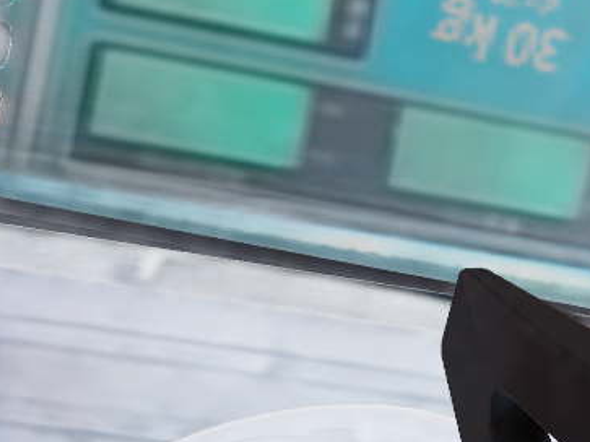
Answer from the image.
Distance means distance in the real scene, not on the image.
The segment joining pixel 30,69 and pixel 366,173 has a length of 9 cm.
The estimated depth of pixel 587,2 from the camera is 27 cm.
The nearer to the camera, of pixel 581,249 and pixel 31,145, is pixel 31,145.
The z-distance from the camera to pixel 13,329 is 23 cm.
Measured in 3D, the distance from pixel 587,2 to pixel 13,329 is 17 cm.
